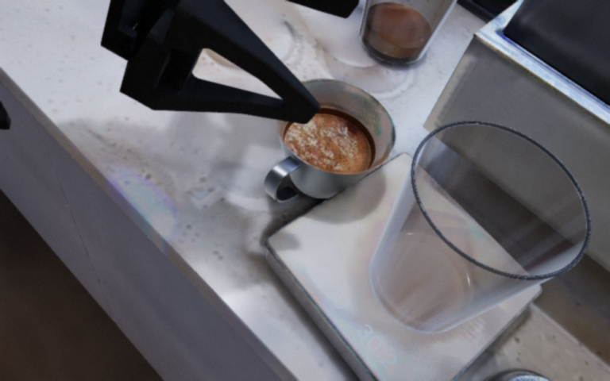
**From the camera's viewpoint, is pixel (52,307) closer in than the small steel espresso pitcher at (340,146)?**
No

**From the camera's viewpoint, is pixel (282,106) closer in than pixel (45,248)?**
Yes

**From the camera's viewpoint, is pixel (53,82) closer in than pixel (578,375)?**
No

